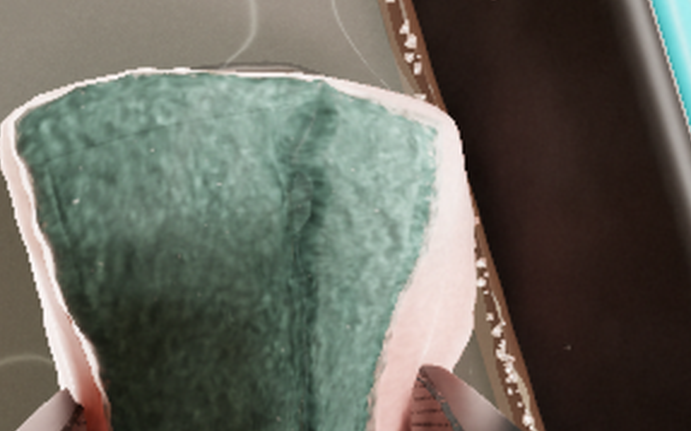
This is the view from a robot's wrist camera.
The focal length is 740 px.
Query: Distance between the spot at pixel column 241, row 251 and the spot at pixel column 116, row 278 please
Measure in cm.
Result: 1.3 centimeters.
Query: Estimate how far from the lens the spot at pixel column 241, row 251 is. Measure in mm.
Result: 74 millimeters.
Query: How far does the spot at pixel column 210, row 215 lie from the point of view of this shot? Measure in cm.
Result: 7.3 centimeters.
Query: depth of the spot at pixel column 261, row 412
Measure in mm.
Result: 77 millimeters.
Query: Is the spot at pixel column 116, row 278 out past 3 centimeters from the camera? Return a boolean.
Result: True
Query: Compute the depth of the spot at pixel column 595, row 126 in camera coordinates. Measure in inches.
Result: 3.1 inches.
